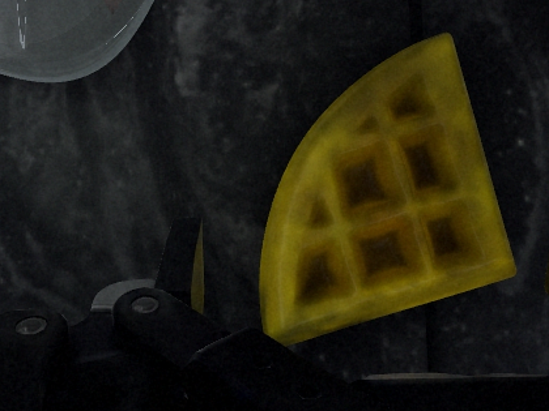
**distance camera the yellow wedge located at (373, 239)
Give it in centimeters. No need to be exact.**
21 cm.

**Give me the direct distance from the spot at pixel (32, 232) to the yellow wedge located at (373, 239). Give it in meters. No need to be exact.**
0.12 m.

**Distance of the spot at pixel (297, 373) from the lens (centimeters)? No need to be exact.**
9 cm.

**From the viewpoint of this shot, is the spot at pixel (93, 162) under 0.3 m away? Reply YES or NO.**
YES.

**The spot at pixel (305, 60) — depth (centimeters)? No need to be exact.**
24 cm.

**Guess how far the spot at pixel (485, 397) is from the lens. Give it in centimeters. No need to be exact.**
10 cm.

